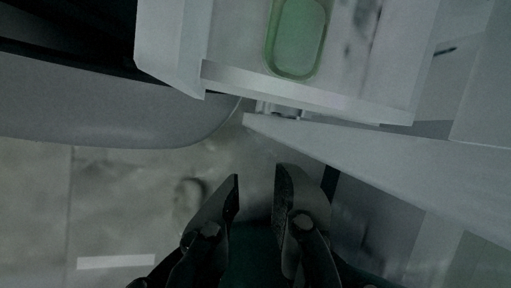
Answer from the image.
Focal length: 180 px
Q: I need to line up with the green soap bar seen at (295, 25). How far sideways, in cm? Answer in a sentence.
A: The left/right displacement of the green soap bar seen at (295, 25) relative to the tool tip is 4.4 centimeters to the right.
Q: What is the Euclidean distance from the gripper fingertips to the point at (399, 69), in cm? Tell me briefly.
A: Distance from the fingertips to the point at (399, 69): 23.2 centimeters.
Q: What's the left-right separation from the fingertips to the point at (280, 5), in cm? Answer in a sentence.
A: Lining my fingers up with the point at (280, 5) takes a sideways move of 2.7 centimeters to the right.
Q: Measure the sideways offset of the point at (352, 41) from the jaws. (Unit: cm) Answer in a sentence.
A: To line the gripper up with the point at (352, 41), it needs to move 13.4 centimeters to the right.
Q: How far ahead of the fingertips, along the gripper's axis, is the green soap bar seen at (295, 25), in cm? Answer in a sentence.
A: In the pointing direction, the distance still to close between the jaws and the green soap bar seen at (295, 25) is 15.2 centimeters.
Q: Give the along-axis distance from the fingertip plane to the point at (352, 41). (Unit: cm) Answer in a sentence.
A: Ignoring sideways offset, the point at (352, 41) is ahead of the fingertips along the gripper's axis by 20.1 centimeters.
